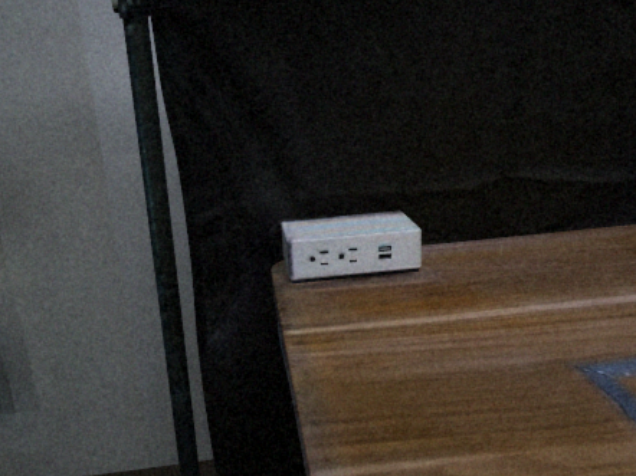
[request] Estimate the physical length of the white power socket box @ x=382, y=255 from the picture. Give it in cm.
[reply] I'd guess 14.3 centimeters.
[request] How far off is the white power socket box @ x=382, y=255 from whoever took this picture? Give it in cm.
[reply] It's 59.6 centimeters away.
